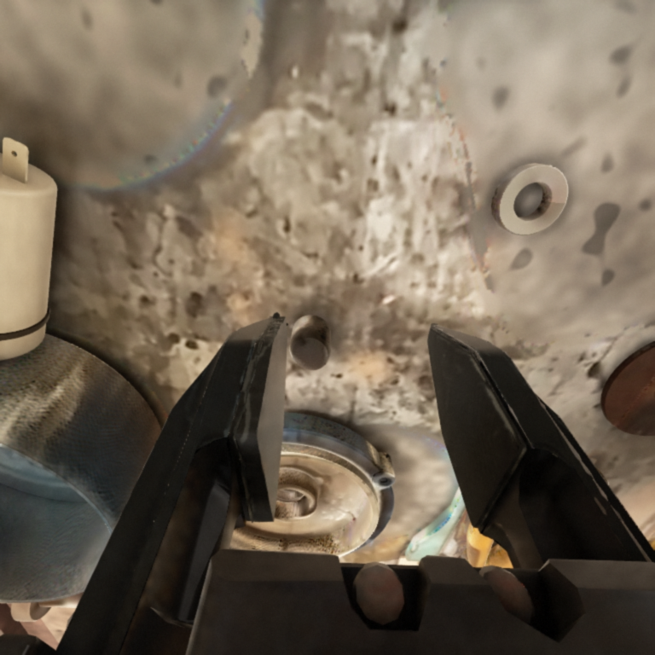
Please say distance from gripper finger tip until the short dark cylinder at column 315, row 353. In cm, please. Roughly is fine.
Approx. 3 centimetres
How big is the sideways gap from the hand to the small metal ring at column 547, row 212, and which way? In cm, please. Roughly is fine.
Right by 7 centimetres
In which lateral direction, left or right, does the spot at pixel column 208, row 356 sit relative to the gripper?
Left
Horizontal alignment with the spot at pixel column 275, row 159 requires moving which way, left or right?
Left
